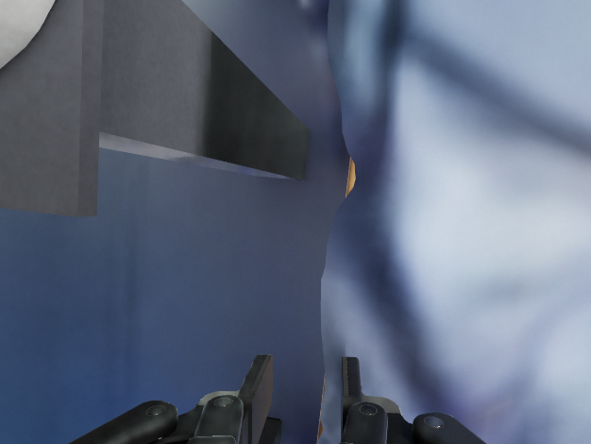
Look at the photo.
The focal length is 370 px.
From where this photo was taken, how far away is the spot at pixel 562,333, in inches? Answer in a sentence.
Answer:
The camera is 5.5 inches from the spot at pixel 562,333.
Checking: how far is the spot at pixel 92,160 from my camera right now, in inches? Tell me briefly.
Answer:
7.3 inches, roughly.
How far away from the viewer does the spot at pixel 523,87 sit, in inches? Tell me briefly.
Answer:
Looks like 5.3 inches.
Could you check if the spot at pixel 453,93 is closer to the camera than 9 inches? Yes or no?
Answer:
Yes.
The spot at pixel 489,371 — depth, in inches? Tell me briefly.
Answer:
Depth: 5.6 inches.
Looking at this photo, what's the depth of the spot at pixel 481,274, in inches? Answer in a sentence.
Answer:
It's roughly 5.6 inches from the lens.
